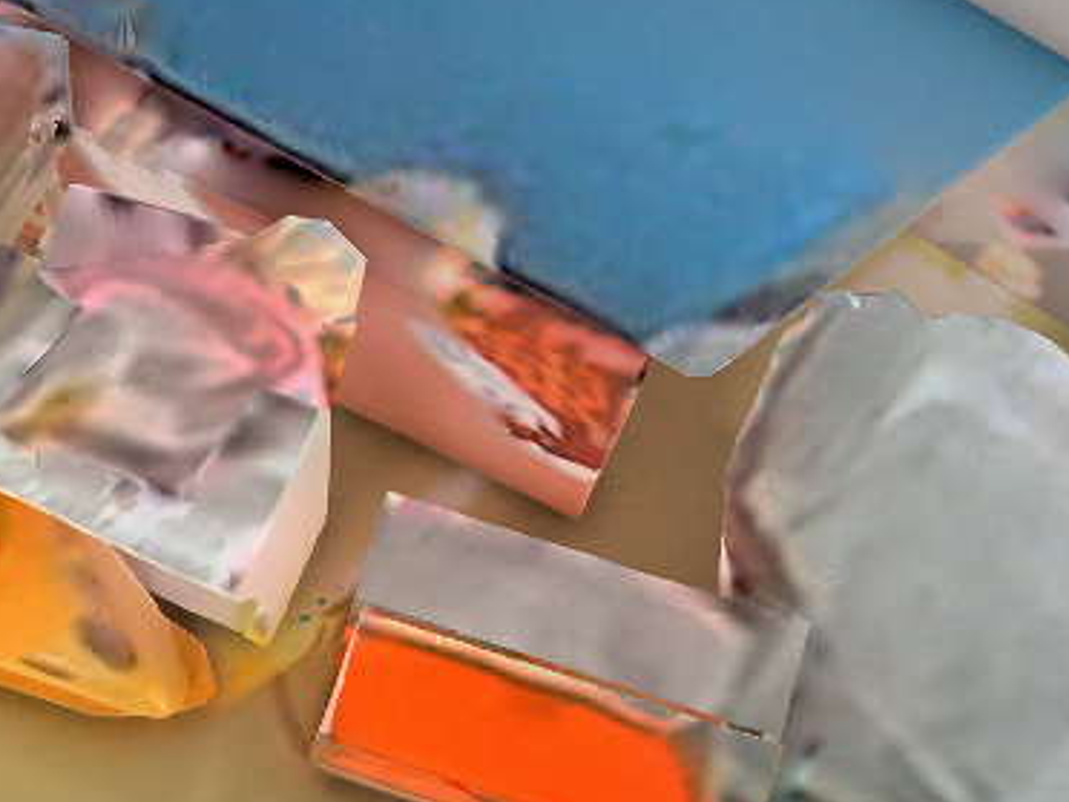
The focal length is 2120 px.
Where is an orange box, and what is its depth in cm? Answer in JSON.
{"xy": [622, 662], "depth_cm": 56.6}
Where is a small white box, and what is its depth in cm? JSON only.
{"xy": [188, 403], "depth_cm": 54.3}
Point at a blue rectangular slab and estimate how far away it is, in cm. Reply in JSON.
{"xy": [498, 93], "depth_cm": 57.9}
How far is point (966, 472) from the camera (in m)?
0.575
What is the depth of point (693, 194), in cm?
56.7
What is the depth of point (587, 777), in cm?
56.5
